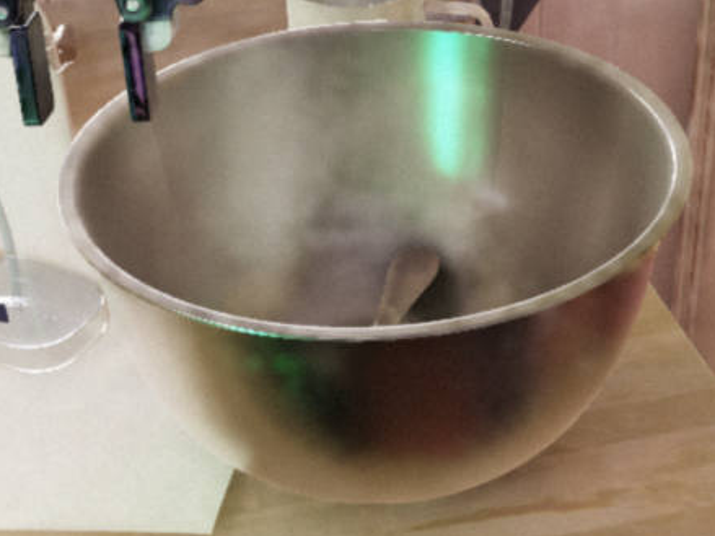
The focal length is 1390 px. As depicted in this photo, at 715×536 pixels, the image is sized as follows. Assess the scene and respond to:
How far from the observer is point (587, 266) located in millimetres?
651

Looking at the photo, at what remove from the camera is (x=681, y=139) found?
1.858 feet

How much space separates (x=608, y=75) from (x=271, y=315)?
202 mm

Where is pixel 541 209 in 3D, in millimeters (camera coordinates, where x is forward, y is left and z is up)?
(675, -89, 28)

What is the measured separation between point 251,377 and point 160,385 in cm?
6.2

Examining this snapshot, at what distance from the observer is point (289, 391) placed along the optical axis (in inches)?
19.68

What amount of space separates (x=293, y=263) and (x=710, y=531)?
0.804 feet

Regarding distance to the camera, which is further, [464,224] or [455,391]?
[464,224]

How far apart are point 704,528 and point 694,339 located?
34.99 inches

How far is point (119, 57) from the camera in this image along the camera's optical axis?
97.0 centimetres

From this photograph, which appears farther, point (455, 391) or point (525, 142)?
point (525, 142)

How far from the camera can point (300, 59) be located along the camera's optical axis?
676 mm

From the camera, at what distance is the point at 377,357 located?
0.483m

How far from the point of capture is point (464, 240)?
2.300ft

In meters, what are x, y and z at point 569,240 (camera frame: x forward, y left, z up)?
(0.663, -0.100, 0.013)

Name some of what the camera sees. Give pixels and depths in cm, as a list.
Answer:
- metal bowl (326, 183): 70.5 cm

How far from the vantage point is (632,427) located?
626mm
